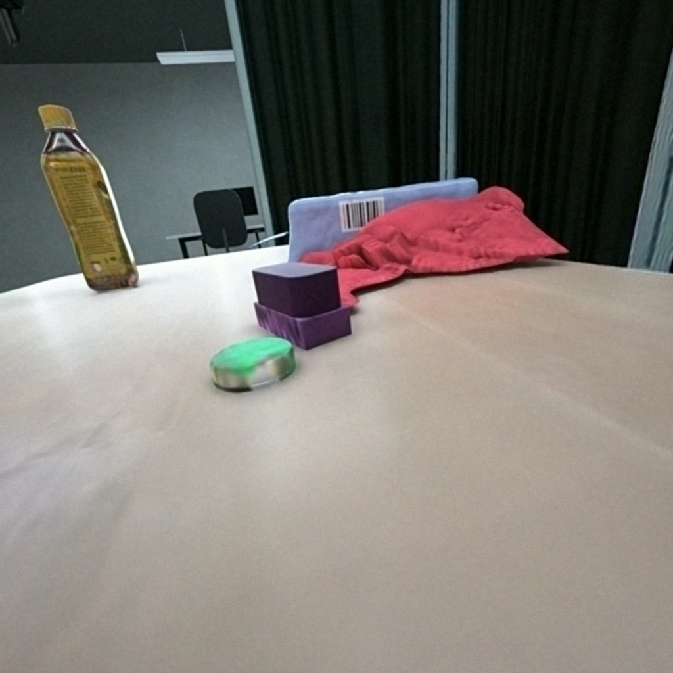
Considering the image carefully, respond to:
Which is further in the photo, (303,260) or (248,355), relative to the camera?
(303,260)

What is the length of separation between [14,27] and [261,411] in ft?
2.422

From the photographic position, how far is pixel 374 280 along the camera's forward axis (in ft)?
0.861

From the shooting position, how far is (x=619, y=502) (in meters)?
0.067

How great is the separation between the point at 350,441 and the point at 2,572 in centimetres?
8.1

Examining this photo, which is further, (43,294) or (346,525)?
(43,294)

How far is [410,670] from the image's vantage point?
46 mm

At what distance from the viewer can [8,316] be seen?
1.135 ft

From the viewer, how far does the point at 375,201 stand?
359 mm

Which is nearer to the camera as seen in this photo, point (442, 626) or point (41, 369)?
point (442, 626)

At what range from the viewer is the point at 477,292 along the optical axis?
0.225 m

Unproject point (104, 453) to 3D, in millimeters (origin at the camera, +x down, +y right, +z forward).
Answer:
(37, -73, 102)

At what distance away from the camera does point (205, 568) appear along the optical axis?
6.4cm

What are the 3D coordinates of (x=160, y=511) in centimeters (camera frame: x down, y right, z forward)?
(4.2, -4.3, 7.8)

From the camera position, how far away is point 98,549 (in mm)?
70

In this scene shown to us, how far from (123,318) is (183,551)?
0.863 ft
